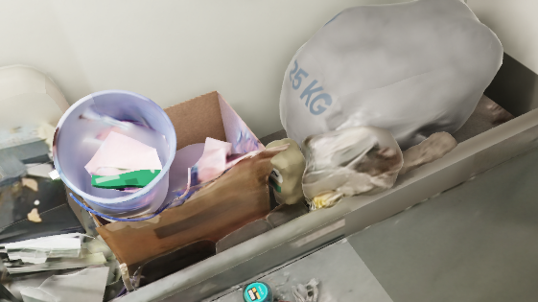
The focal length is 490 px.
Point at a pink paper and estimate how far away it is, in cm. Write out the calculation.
Pixel: (120, 151)
Edges: (94, 155), (156, 148)
Span in pixels = √((156 - 94)² + (155 - 148)²) = 62 px
Physical span ≈ 12.3 cm
Depth = focal length · physical span / span in pixels = 490 · 12.3 / 62 = 97.2 cm
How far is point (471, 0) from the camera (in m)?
1.38
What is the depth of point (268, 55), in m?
1.21
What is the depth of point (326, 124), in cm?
107.0
